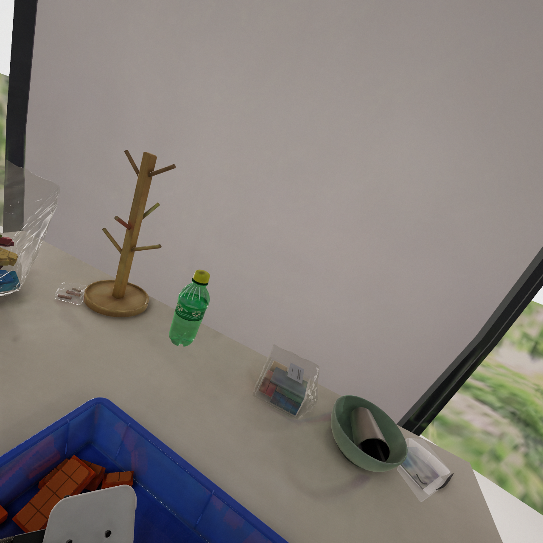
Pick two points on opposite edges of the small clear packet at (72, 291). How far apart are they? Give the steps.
True size ≈ 5.1 cm
Opposite edges: (59, 288), (83, 294)
Size in pixels = √((83 − 59)² + (294 − 288)²) = 25 px
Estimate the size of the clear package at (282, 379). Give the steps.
True size ≈ 12.1 cm
Opposite edges: (262, 370), (317, 396)
Size in pixels = √((317 − 262)² + (396 − 370)²) = 61 px
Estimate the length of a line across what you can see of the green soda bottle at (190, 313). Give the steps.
True size ≈ 5.6 cm
Opposite edges: (175, 308), (203, 317)
Size in pixels = √((203 − 175)² + (317 − 308)²) = 29 px
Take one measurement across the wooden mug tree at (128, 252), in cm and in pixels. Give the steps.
True size ≈ 33.4 cm
Opposite edges: (111, 316), (155, 155)
Size in pixels = √((155 − 111)² + (316 − 155)²) = 167 px
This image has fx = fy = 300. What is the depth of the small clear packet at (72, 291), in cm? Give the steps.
Distance from the camera = focal length × true size / size in pixels = 300 × 5.1 / 25 = 61.2 cm
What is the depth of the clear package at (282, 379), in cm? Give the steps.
Distance from the camera = focal length × true size / size in pixels = 300 × 12.1 / 61 = 59.5 cm
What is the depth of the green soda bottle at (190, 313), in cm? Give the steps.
Distance from the camera = focal length × true size / size in pixels = 300 × 5.6 / 29 = 57.9 cm
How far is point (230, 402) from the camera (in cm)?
53.1
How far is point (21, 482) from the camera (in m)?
0.31
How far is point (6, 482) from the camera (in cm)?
28.9
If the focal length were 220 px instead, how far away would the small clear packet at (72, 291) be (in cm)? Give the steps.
Distance from the camera = focal length × true size / size in pixels = 220 × 5.1 / 25 = 44.9 cm
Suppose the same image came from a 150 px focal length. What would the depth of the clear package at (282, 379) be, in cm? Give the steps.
Distance from the camera = focal length × true size / size in pixels = 150 × 12.1 / 61 = 29.8 cm
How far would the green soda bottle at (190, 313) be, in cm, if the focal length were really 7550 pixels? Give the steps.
Distance from the camera = focal length × true size / size in pixels = 7550 × 5.6 / 29 = 1457.9 cm
